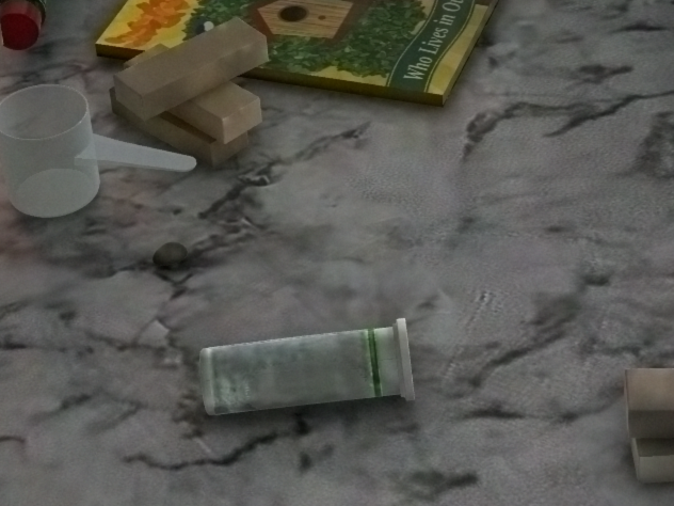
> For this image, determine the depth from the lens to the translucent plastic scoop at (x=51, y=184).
97.9 cm
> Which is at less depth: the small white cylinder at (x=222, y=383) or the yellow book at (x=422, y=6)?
The small white cylinder
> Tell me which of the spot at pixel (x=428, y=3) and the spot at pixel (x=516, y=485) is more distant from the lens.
The spot at pixel (x=428, y=3)
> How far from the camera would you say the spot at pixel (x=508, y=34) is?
109.2 cm
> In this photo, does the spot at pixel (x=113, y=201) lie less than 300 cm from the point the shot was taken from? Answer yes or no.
Yes
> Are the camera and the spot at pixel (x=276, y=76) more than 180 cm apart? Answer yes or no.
No
